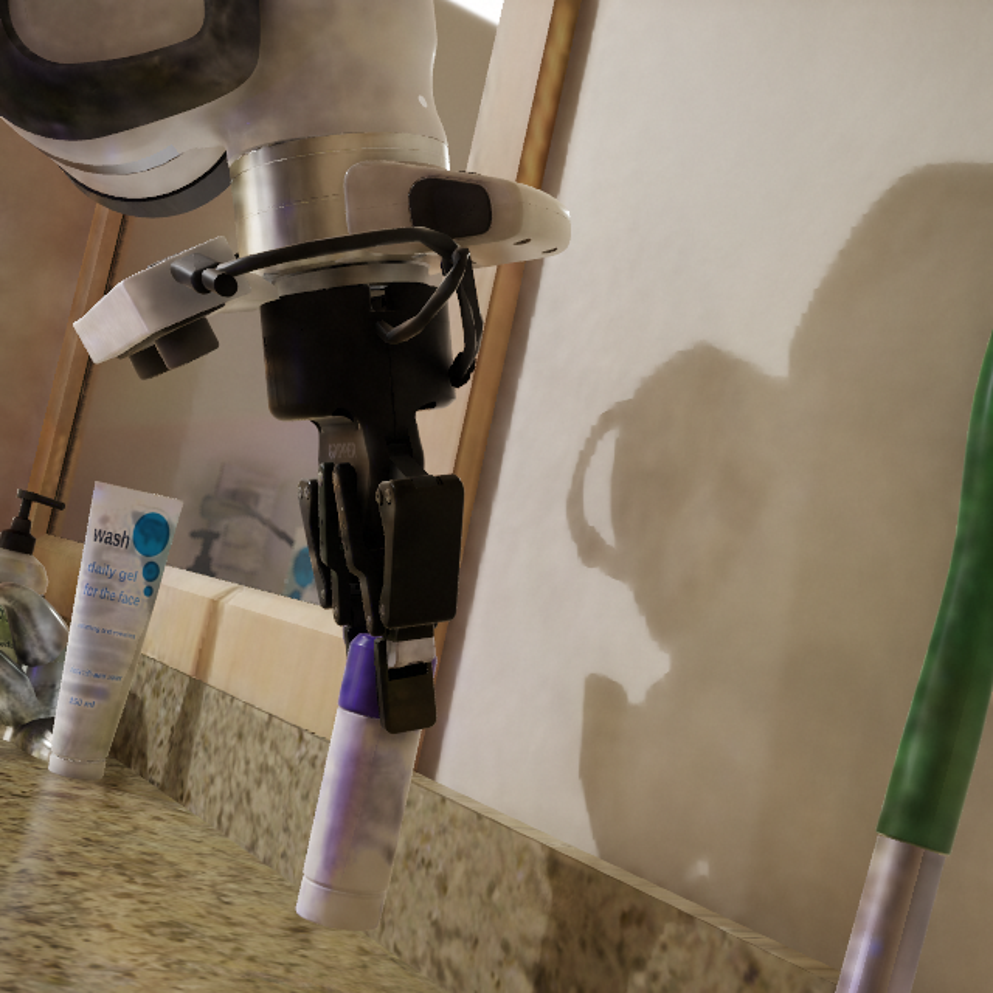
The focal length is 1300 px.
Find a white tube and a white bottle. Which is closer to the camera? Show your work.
White tube: pixel (118, 532), depth ≈ 87.6 cm
White bottle: pixel (352, 835), depth ≈ 51.1 cm
Comparison: 51.1 < 87.6
Closer: white bottle
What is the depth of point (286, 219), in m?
0.484
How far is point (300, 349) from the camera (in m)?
0.495
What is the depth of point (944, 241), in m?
0.456
